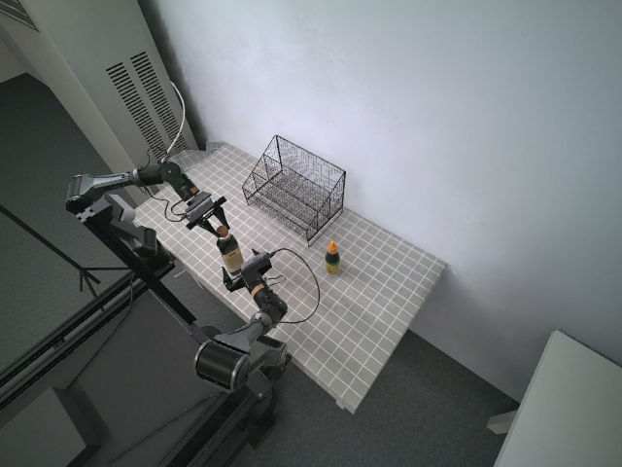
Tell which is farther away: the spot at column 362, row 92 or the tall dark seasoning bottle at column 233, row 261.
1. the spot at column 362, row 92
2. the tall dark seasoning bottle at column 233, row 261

2

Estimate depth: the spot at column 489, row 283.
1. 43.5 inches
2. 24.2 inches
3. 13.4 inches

1

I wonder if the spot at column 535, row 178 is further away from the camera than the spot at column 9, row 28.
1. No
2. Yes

1

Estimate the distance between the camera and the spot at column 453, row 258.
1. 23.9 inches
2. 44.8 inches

2

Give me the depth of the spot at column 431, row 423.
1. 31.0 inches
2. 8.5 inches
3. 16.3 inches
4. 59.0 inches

4

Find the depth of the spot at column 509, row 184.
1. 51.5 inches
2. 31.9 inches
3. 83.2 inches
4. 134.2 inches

2

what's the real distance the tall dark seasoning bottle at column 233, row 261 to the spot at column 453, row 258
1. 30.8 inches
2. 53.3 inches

1

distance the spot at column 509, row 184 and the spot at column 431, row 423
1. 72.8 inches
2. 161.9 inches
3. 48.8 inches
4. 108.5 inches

3

